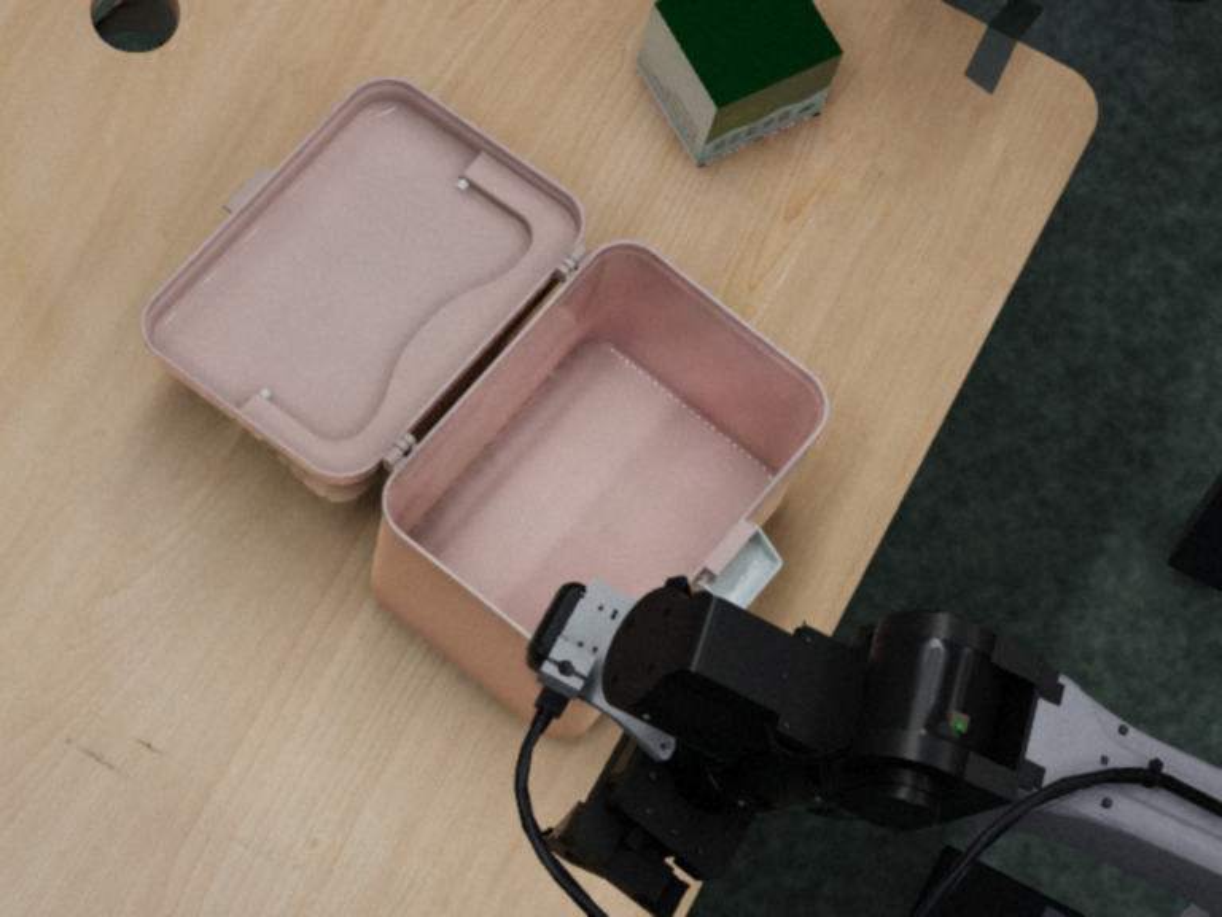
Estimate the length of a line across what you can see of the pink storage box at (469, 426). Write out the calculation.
Actual size ≈ 21.1 cm
Endpoints: (377, 542), (621, 239)
Size in pixels = sqrt((621 - 377)^2 + (542 - 239)^2) = 389 px
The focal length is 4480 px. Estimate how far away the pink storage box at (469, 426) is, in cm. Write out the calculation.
Distance = focal length * actual size / size in pixels = 4480 * 21.1 / 389 = 243.0 cm
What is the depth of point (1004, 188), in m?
2.578
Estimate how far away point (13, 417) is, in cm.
244.3
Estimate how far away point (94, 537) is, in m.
2.424
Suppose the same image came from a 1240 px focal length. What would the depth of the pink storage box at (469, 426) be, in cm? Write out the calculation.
Distance = focal length * actual size / size in pixels = 1240 * 21.1 / 389 = 67.3 cm
